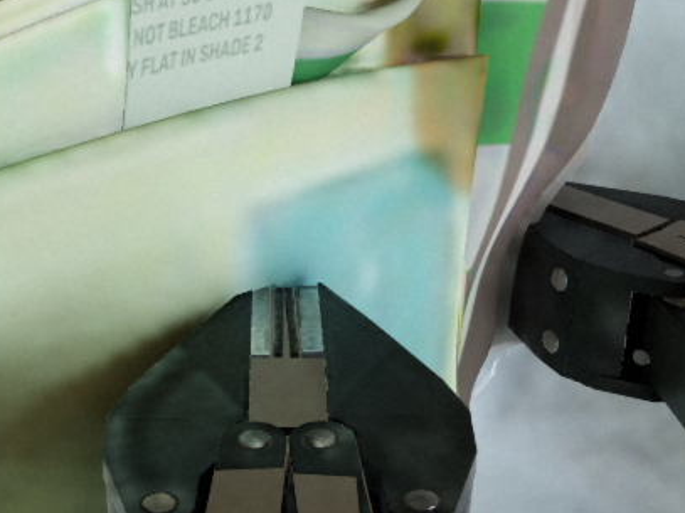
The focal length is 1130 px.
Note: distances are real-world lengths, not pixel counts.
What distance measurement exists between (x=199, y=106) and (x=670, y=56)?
160 mm

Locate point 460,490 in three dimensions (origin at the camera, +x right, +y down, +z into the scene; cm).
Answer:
(1.3, 2.6, 12.5)

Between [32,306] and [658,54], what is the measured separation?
0.19 m

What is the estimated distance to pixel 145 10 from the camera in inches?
5.60

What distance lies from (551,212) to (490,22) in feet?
0.21

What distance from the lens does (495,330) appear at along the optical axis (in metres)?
0.25

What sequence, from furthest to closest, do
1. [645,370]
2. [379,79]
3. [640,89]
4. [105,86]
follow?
[640,89] > [645,370] > [379,79] > [105,86]

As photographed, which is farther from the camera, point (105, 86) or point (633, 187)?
point (633, 187)

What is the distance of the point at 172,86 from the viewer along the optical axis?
0.15m

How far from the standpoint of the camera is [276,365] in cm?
14.9

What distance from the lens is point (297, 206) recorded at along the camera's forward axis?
0.550 ft

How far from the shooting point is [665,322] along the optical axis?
214 mm

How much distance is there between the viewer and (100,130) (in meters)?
0.14

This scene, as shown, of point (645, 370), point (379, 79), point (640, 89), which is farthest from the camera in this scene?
point (640, 89)

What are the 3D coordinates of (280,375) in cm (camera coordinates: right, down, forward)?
(-0.8, 1.5, 14.6)

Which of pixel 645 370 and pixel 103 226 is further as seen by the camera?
pixel 645 370

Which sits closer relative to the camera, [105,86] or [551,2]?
[105,86]

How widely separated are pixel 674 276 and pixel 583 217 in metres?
0.03

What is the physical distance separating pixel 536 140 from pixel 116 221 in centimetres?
8.9

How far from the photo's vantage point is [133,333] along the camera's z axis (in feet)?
0.51

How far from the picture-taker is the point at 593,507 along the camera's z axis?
11.98 inches

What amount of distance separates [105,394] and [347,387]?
0.04 m

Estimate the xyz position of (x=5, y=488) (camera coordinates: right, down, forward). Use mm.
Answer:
(-46, 31, 150)
